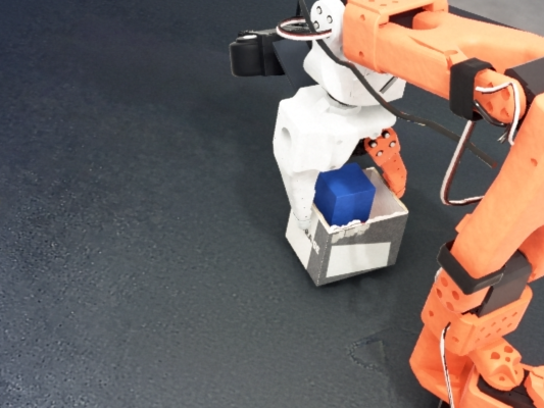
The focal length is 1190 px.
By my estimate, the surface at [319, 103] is 72cm from the camera.
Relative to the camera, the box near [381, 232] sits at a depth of 78cm.
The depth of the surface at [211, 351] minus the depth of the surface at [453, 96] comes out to 16cm.
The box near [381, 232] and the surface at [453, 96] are 21cm apart.
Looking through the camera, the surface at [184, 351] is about 74cm away.
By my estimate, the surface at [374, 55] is 64cm from the camera.
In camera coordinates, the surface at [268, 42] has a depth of 75cm.
